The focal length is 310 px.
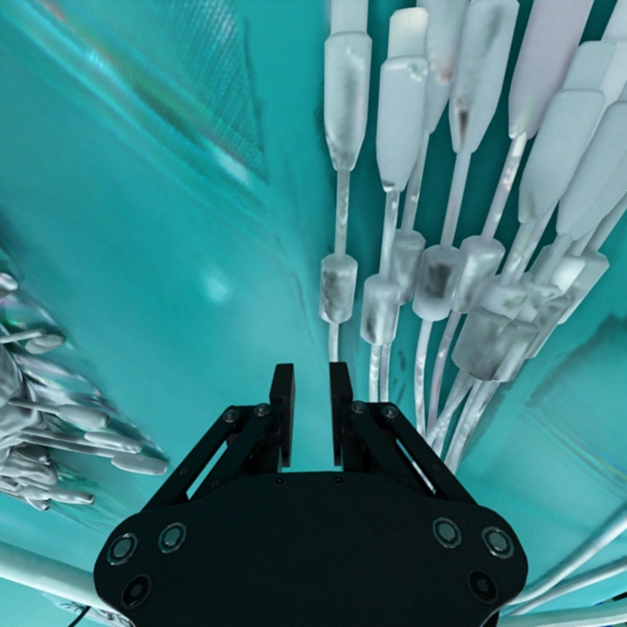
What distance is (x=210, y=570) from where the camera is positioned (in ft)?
0.206

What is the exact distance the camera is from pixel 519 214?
11.5cm

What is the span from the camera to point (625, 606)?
197mm

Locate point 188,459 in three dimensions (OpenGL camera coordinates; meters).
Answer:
(-0.035, -0.041, -0.087)

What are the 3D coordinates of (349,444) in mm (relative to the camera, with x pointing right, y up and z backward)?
(11, -41, -96)

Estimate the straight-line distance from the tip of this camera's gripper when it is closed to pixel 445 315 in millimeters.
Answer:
66

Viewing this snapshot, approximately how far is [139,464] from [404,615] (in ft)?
0.852

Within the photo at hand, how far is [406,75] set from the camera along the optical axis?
0.099 m

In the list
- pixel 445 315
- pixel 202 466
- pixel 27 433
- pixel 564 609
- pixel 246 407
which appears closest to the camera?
pixel 202 466

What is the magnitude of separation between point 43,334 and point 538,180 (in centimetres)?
28.2

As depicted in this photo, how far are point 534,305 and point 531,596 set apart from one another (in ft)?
0.957

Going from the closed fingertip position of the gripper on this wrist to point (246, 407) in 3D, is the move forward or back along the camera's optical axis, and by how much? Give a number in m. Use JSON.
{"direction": "back", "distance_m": 0.024}

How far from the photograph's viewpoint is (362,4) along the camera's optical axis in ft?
0.318

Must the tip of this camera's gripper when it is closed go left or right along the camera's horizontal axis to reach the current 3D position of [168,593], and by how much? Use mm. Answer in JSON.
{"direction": "left", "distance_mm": 28}

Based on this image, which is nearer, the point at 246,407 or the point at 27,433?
the point at 246,407

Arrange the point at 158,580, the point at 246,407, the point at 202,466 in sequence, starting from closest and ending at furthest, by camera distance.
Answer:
1. the point at 158,580
2. the point at 202,466
3. the point at 246,407

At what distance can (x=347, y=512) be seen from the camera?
7.2 centimetres

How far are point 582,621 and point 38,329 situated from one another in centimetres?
38.9

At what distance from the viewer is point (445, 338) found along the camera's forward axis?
157 millimetres

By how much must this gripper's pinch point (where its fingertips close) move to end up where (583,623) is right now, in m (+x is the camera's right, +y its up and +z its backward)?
(0.166, -0.163, -0.056)

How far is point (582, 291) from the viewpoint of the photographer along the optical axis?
12.5 cm

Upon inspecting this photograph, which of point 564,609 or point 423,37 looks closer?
point 423,37

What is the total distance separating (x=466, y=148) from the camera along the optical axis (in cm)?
11.0

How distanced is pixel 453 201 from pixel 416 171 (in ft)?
0.060

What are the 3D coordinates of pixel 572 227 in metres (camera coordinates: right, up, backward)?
(0.094, 0.031, -0.112)

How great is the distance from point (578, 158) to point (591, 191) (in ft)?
0.040

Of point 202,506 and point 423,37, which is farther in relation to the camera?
point 423,37
